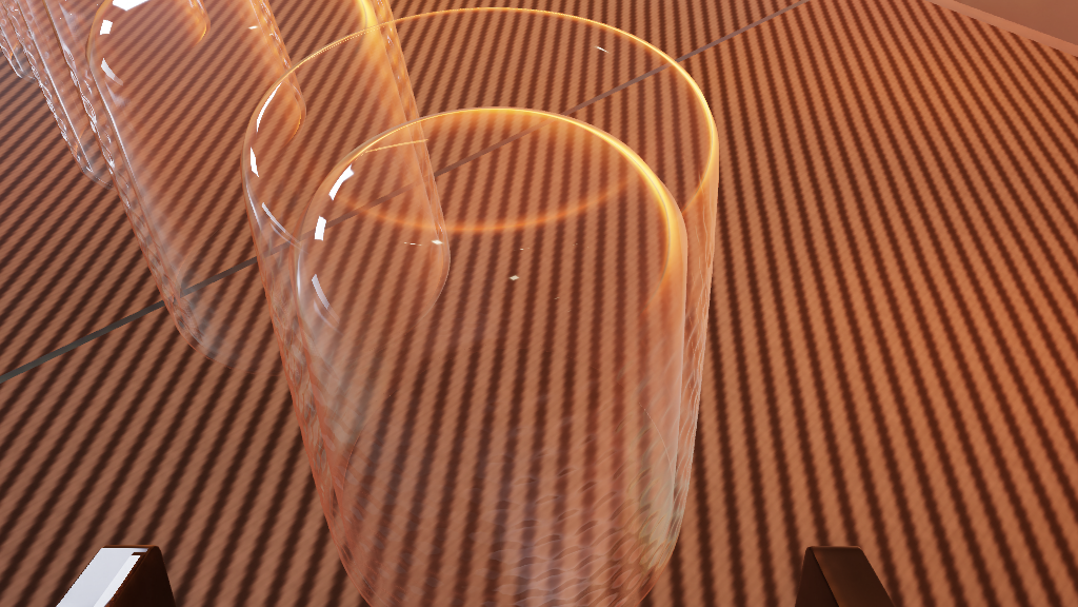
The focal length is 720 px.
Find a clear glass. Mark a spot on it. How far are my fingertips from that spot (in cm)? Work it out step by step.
Where the fingertips would meet: at (493, 531), depth ≈ 11.2 cm
Clear glass: at (569, 249), depth ≈ 7.5 cm
Forward = object depth - fingertip depth = 7.5 - 11.2 = -3.7 cm
Right of the fingertips ≈ 1.0 cm
Down from the fingertips ≈ -4.1 cm
Total distance = √(forward² + right² + down²) = √((-3.7)² + 1.0² + (-4.1)²) = 5.6 cm
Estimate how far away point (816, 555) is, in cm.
9.3
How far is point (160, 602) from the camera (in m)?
0.096
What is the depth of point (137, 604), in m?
0.090
